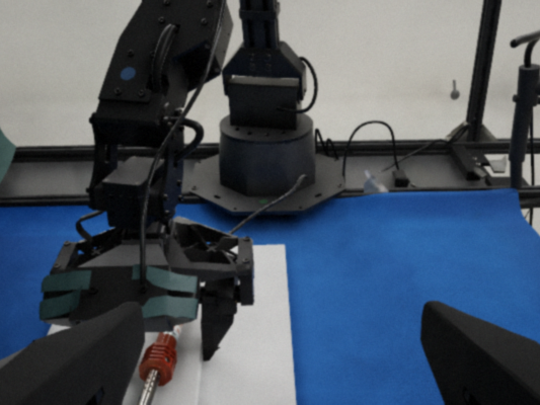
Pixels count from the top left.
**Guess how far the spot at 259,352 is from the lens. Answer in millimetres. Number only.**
525

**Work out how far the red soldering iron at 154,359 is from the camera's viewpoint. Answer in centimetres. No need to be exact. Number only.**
46

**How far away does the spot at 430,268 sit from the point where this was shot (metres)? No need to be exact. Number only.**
0.66

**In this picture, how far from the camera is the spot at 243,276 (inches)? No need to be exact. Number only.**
18

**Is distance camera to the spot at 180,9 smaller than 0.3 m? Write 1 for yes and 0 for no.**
0

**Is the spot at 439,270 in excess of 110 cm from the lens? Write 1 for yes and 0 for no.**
0

